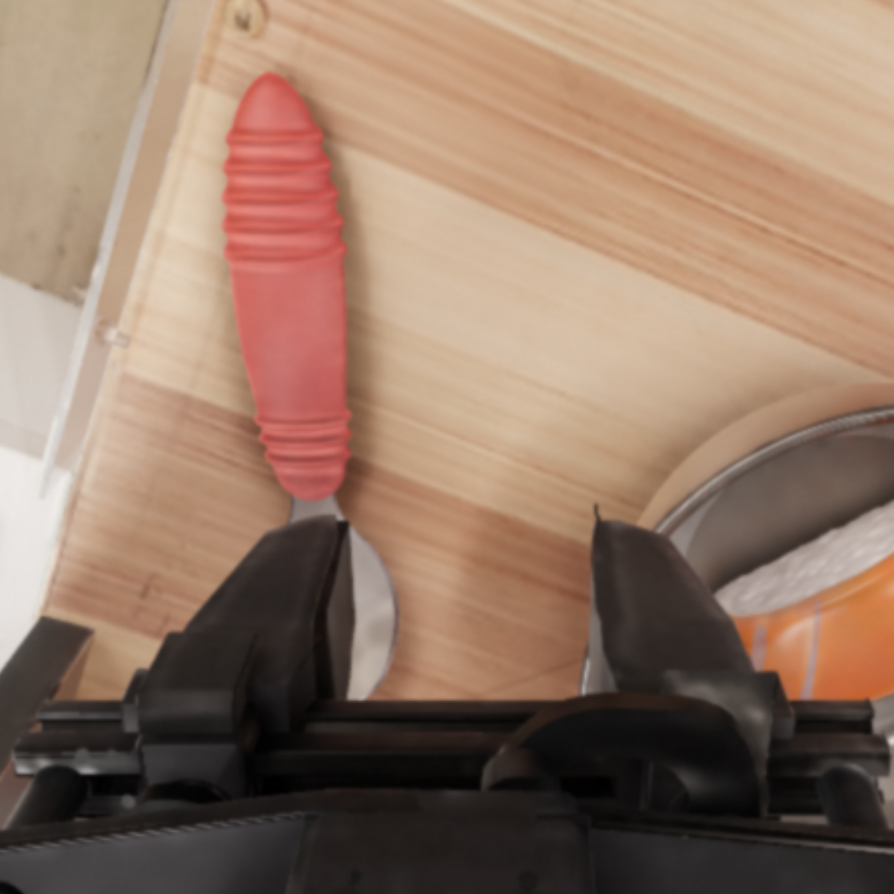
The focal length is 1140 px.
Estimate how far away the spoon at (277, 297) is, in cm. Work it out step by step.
True span ≈ 2.1 cm
Opposite edges: (233, 301), (345, 293)
Span in pixels = sqrt((345 - 233)^2 + (301 - 293)^2) = 112 px
Depth = focal length * true span / span in pixels = 1140 * 2.1 / 112 = 21.4 cm
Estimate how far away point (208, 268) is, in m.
0.22
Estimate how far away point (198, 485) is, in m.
0.24
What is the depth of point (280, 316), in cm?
21.4
